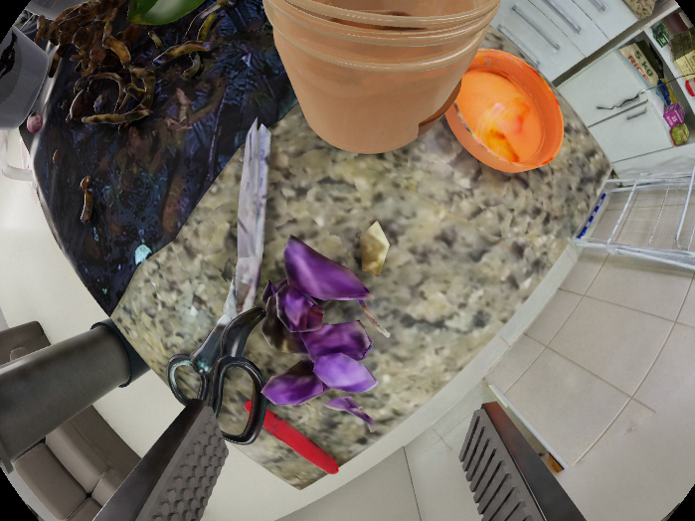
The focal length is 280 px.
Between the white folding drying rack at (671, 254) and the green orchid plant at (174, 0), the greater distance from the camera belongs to the white folding drying rack.
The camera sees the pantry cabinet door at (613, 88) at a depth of 733 millimetres.
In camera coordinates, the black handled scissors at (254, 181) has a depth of 139 millimetres.
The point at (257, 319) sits 138 millimetres from the camera.
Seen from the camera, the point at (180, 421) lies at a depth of 58 millimetres.
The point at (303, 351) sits 131 millimetres from the camera.
